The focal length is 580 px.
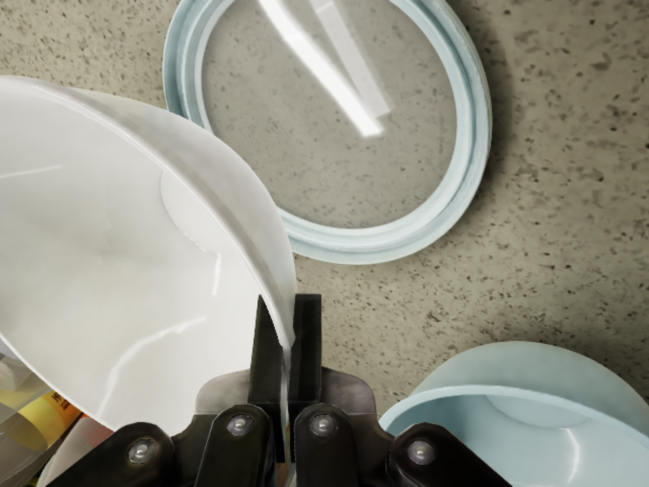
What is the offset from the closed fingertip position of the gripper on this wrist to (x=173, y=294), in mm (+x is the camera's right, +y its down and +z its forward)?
(-47, -2, 59)

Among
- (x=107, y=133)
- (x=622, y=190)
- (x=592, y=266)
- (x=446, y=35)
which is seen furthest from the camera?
(x=592, y=266)

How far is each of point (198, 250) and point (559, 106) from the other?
0.18m

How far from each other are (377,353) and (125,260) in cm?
26.0

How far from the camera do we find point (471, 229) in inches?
13.39

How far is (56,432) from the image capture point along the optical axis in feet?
1.31

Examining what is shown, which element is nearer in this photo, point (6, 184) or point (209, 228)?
point (6, 184)

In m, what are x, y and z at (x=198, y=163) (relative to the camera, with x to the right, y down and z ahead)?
(-0.028, -0.018, 0.130)

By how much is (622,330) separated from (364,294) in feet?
0.52

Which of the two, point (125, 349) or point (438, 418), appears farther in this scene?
point (438, 418)

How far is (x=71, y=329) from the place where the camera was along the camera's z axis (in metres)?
0.21

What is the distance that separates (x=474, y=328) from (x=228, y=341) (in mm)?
225

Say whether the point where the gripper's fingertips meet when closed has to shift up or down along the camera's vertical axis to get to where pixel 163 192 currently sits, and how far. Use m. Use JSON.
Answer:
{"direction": "up", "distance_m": 0.039}

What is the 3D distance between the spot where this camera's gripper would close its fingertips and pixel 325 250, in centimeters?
22.2

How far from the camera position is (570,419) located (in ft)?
1.31

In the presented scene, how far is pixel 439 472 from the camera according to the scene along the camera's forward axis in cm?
10.7

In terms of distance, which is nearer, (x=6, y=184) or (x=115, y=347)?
(x=6, y=184)

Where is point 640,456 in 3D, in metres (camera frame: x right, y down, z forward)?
(0.196, 0.132, 0.365)

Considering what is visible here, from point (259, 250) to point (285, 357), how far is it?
0.089 feet

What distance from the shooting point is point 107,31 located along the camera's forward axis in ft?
1.15

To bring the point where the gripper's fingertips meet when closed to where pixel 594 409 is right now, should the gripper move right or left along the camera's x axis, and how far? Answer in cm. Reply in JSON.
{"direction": "right", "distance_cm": 13.6}

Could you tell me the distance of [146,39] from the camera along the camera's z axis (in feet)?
1.13

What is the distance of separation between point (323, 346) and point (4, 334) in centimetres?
28.3

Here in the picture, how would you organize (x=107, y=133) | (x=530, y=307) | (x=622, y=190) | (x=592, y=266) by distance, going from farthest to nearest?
(x=530, y=307)
(x=592, y=266)
(x=622, y=190)
(x=107, y=133)

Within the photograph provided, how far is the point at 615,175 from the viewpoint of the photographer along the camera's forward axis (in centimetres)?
28.9

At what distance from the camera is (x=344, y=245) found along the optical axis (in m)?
0.37

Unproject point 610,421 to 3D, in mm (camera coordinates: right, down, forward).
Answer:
(135, 84, 277)
